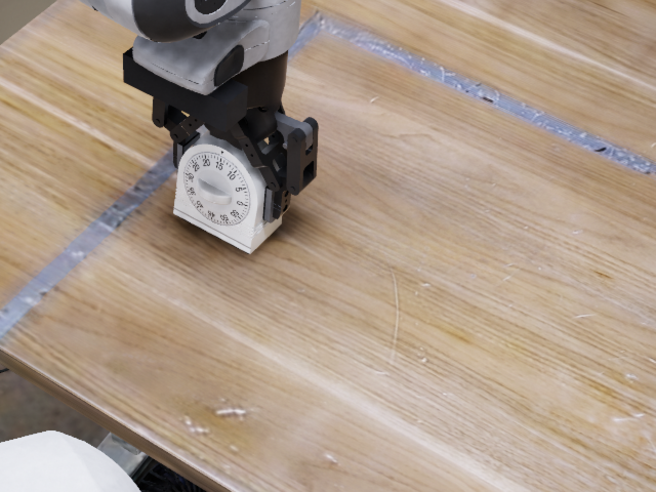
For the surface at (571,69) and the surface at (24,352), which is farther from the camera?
surface at (571,69)
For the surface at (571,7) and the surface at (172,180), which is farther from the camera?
surface at (571,7)
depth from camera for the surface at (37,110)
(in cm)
116.4
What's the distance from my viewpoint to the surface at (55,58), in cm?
120.8
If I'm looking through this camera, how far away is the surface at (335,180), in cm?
112.8
